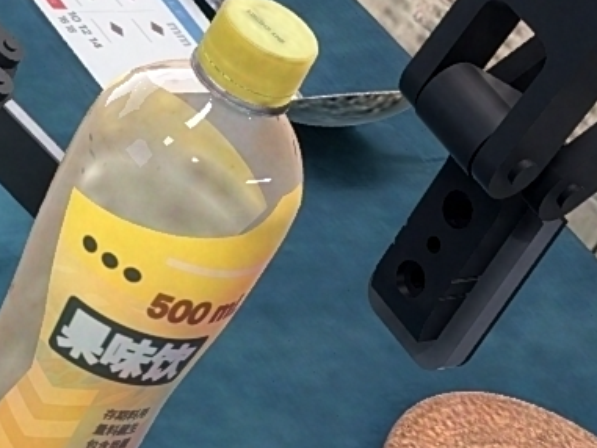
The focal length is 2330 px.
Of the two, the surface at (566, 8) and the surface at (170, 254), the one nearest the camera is the surface at (566, 8).
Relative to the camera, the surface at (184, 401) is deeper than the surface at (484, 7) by 51 cm.
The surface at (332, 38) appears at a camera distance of 115 cm.
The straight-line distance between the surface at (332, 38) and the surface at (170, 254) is 51 cm.
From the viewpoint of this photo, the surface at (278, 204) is 66 cm away.
